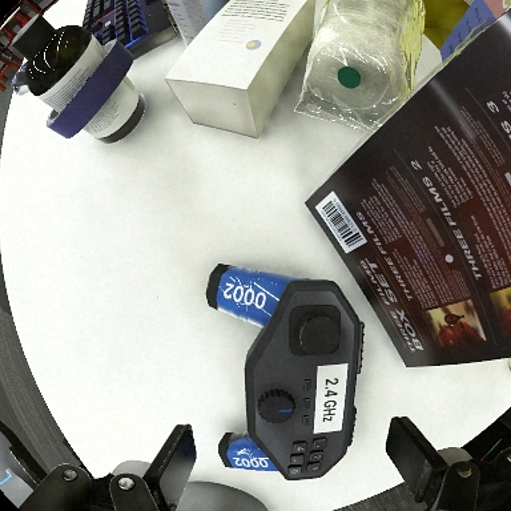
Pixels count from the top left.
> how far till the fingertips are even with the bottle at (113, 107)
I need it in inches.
around 1.3 inches
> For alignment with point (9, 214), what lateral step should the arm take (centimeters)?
34.5 centimeters left
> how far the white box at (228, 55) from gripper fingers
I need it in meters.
around 0.206 meters
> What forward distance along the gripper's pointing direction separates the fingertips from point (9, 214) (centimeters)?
around 7.8 centimeters
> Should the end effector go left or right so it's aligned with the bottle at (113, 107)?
left
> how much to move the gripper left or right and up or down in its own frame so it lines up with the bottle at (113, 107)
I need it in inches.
5.2 inches left / 7.7 inches up
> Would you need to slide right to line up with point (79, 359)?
no
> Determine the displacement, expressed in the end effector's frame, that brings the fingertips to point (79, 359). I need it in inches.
7.6 inches left / 0.5 inches down / 2.8 inches forward
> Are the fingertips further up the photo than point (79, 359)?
no
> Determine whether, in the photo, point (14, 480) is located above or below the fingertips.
below
